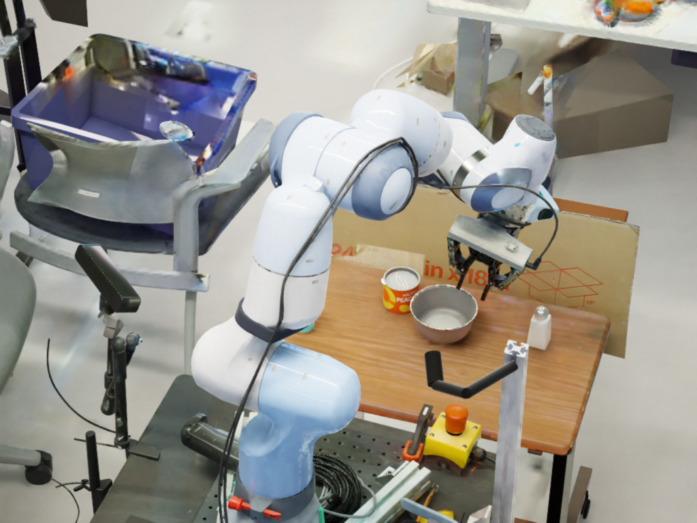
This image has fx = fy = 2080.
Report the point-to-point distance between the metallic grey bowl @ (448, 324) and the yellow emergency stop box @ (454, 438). The metallic grey bowl @ (448, 324) and the yellow emergency stop box @ (454, 438) are 0.33 metres apart.
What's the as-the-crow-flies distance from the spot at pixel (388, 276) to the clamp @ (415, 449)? Straight-line distance, the spot at pixel (388, 276) to the clamp @ (415, 449): 0.39 metres.
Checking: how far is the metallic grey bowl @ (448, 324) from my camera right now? The camera's distance to the metallic grey bowl @ (448, 324) comes out to 3.66 metres.
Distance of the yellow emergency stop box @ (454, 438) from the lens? From where the picture was taken, the yellow emergency stop box @ (454, 438) is about 3.38 metres away.
